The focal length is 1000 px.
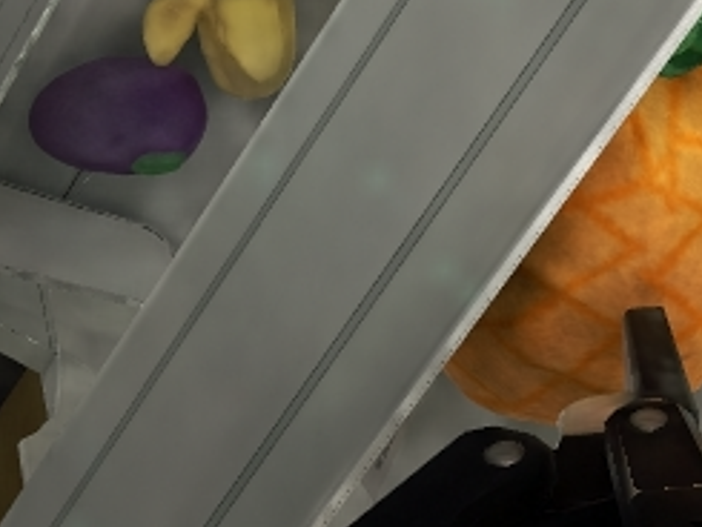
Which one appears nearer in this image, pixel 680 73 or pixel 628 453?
pixel 628 453

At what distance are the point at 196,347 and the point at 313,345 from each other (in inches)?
1.73

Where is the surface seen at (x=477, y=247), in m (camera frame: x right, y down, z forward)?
(0.021, -0.003, 0.164)

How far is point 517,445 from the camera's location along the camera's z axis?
0.397 feet

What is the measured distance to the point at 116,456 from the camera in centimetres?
24.4

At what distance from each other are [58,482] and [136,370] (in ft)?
0.121

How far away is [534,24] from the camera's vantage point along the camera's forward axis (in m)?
0.168

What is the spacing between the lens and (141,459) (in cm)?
23.4

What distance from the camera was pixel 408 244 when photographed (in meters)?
0.179

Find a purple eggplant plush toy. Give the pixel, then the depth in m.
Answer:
[136,107], 0.523 m

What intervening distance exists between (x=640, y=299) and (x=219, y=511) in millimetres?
90

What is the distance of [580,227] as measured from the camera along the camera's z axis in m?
0.183

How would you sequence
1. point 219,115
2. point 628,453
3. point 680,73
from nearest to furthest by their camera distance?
point 628,453 < point 680,73 < point 219,115

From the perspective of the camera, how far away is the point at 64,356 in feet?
1.837

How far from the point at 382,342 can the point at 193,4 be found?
377 millimetres

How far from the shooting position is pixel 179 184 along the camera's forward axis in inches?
24.42

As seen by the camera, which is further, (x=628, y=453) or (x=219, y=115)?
(x=219, y=115)

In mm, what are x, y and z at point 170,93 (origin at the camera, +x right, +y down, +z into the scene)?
(-90, -88, 533)
